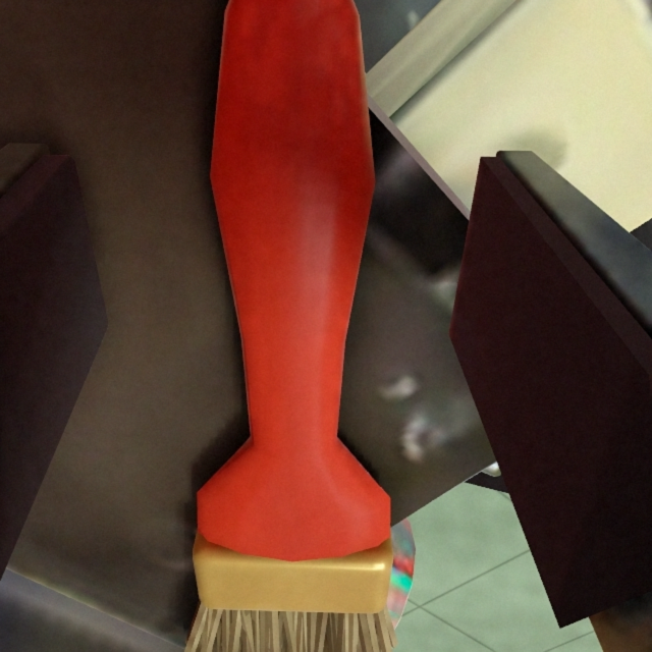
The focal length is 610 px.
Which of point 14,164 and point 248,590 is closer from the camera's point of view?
point 14,164

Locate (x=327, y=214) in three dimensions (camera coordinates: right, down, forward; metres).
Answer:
(0.000, -0.013, 0.071)

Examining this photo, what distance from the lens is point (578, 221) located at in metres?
0.05

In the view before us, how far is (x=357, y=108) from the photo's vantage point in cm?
6.6

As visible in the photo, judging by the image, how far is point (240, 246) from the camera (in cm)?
7.5

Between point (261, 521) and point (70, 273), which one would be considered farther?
point (261, 521)

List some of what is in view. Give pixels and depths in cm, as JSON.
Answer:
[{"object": "red handled paint brush", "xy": [324, 515], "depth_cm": 10.2}]

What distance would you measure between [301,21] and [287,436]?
57 mm

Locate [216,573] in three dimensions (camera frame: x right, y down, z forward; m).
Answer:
(-0.020, 0.045, 0.110)

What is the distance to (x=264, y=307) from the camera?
0.08 m

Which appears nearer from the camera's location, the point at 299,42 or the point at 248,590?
the point at 299,42

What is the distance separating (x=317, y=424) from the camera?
0.09 metres

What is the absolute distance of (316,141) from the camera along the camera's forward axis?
0.07 meters

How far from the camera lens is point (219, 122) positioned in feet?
0.22

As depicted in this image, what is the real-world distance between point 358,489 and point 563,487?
0.191ft

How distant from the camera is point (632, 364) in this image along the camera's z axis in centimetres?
3.8

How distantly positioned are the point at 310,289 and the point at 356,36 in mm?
30
